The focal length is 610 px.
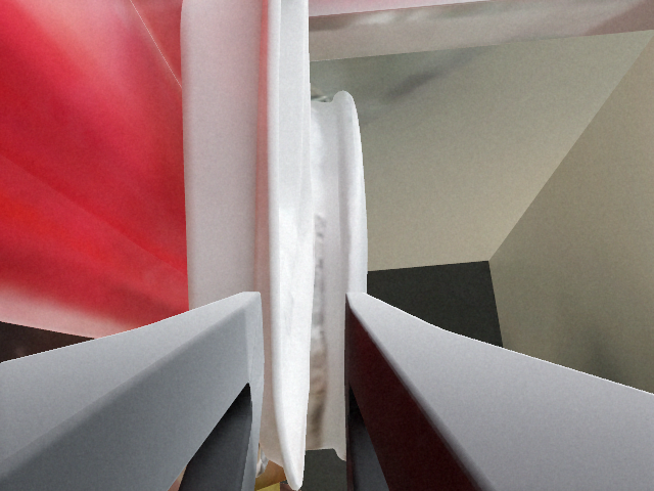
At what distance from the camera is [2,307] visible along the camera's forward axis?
0.359ft

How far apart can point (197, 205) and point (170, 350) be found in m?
0.076

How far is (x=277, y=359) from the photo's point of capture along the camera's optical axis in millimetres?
108

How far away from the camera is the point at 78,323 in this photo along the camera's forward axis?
5.46 inches

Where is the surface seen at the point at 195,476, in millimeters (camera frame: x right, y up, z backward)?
(-15, -27, -71)

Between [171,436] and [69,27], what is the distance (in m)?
0.060

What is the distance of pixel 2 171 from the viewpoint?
85 millimetres

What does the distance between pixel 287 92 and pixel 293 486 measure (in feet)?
0.547

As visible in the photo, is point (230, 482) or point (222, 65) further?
point (222, 65)

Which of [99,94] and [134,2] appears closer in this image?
[99,94]

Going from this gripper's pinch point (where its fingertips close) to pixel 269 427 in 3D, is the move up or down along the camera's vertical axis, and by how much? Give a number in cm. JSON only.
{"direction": "down", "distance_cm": 2.2}

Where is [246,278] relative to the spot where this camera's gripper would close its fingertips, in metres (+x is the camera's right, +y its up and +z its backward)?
(-0.012, 0.007, -0.026)

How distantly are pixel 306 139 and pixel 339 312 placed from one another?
0.102 metres

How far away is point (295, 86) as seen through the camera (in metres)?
0.249

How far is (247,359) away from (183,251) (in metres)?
0.087

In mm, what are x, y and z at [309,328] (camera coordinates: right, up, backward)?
(-6, -28, -207)

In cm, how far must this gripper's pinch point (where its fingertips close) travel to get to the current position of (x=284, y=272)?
12.0

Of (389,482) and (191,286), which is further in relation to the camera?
(191,286)

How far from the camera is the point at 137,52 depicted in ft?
0.355

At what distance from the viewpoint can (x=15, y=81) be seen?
0.072m

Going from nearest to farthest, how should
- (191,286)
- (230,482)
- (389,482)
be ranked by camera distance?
(389,482) → (230,482) → (191,286)

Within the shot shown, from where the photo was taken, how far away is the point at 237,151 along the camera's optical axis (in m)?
0.109

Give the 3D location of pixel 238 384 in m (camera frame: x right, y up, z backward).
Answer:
(-0.010, -0.015, -0.068)

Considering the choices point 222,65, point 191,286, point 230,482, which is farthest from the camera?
point 191,286

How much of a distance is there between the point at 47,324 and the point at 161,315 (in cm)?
3.2

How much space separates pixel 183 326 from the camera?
56 millimetres

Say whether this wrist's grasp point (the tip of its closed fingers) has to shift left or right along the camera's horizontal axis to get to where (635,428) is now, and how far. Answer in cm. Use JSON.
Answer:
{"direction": "right", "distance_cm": 1.7}
